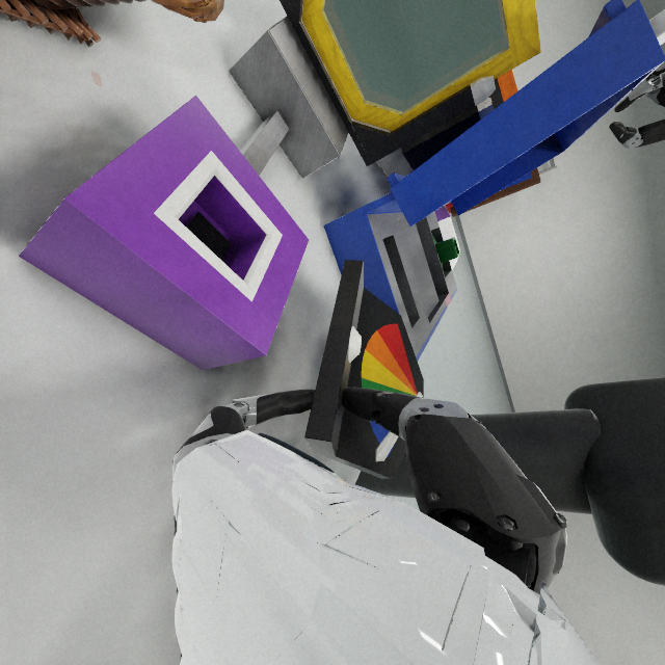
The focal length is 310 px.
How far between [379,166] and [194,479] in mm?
476

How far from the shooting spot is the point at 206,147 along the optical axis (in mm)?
121

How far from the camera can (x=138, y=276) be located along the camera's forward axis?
9.8cm

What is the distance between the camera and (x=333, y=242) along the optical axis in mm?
275

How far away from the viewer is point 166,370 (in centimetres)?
13.6

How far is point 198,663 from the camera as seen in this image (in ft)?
0.241

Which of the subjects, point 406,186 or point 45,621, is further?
point 406,186

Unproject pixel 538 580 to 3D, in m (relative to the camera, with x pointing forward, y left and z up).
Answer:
(0.068, -0.045, -0.055)

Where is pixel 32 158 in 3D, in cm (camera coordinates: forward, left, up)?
(11.2, 10.9, 6.3)

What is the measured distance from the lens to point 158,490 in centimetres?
12.3

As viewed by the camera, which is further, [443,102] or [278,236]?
[443,102]

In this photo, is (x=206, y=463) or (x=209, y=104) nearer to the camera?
(x=206, y=463)

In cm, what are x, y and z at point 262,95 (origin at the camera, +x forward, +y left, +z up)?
(21.6, 4.9, 16.7)

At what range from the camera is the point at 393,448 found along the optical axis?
179mm

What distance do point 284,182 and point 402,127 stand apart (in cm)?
10.2

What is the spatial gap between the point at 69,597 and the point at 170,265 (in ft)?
0.358

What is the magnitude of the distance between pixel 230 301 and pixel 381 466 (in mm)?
119

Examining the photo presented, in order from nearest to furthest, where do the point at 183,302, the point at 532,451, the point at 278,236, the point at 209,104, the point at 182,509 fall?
the point at 182,509, the point at 183,302, the point at 278,236, the point at 209,104, the point at 532,451

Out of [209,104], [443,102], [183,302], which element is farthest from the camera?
[443,102]

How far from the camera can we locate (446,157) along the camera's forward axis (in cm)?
21.1

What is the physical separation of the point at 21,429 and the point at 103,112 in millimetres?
134

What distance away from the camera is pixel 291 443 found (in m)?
0.189

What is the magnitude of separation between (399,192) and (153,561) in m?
0.254
